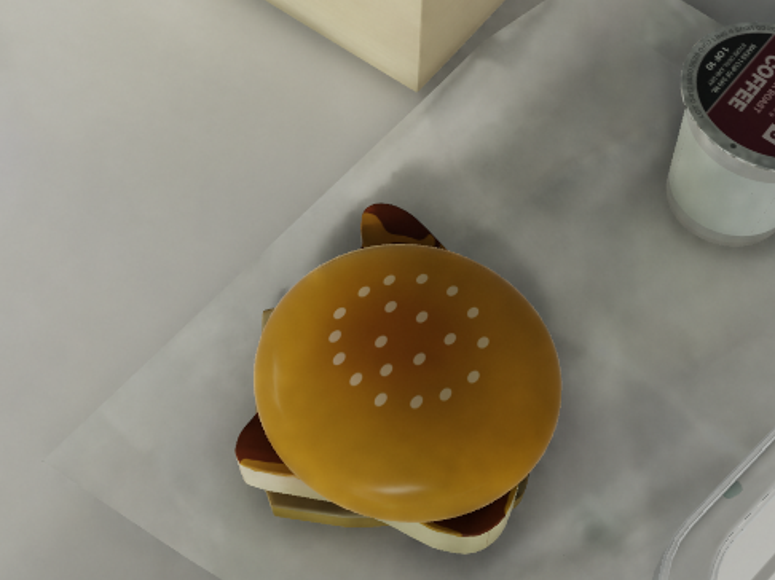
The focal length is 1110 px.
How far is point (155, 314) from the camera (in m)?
0.29
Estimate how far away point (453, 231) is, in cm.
31.0
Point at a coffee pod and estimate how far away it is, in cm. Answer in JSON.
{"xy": [743, 96], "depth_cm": 28.8}
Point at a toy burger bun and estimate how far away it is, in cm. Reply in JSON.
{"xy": [418, 397], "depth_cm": 24.7}
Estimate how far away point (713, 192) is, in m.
0.30
